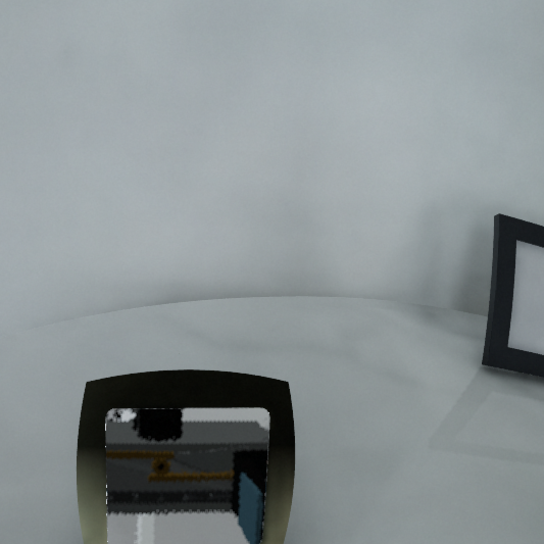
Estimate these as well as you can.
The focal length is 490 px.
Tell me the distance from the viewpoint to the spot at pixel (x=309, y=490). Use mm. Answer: 203
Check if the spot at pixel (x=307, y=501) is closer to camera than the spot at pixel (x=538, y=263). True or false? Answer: True
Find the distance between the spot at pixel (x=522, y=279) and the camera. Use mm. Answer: 364
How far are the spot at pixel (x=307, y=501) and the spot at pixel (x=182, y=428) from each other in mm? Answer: 95
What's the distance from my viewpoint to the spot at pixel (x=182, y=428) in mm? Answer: 131
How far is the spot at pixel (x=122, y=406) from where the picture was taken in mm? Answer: 127
